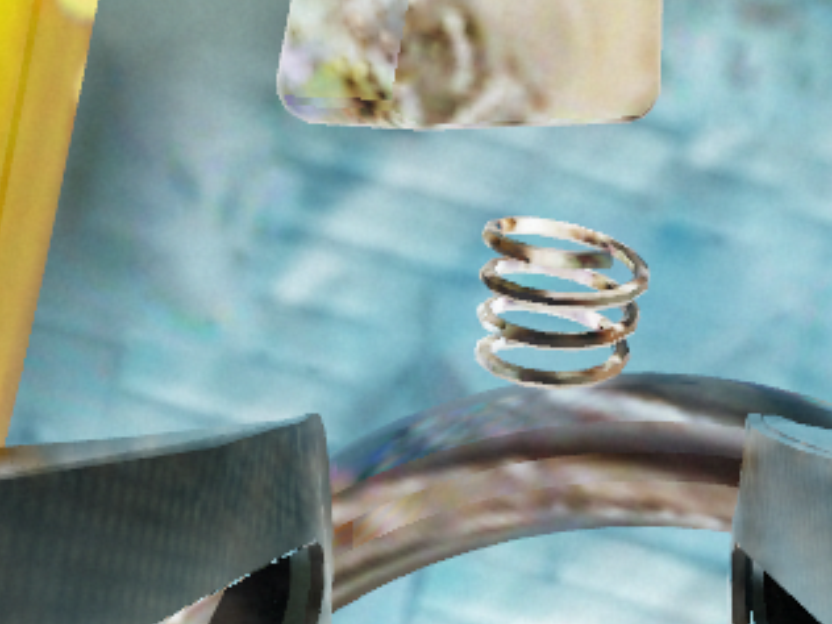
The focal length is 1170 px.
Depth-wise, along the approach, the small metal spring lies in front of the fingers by 1.6 in.
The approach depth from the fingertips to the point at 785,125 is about 2.5 in.
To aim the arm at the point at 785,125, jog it 1.2 in to the right and 0.8 in up.
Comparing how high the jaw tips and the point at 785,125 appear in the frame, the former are lower.
